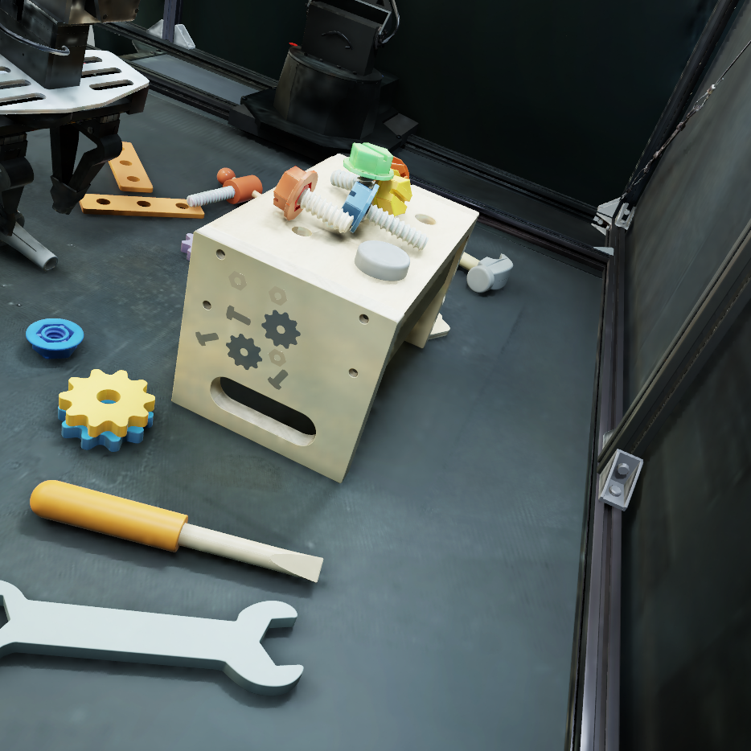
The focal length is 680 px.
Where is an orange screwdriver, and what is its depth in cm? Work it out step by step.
Location: (136, 516)
Edge pixels: (31, 494), (320, 570)
Size in the image = √((320 − 31)² + (570 − 494)²) = 299 px
Actual size ≈ 15.2 cm
Depth = focal length × actual size ÷ size in the image = 680 × 15.2 ÷ 299 = 34.6 cm
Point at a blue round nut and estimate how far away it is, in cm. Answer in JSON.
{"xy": [55, 334], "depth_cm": 45.7}
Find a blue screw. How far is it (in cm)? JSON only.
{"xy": [364, 207], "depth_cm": 41.1}
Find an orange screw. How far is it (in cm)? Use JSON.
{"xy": [292, 202], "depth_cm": 40.2}
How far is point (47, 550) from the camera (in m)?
0.340
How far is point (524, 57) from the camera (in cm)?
92.9
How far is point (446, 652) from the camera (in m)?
0.359
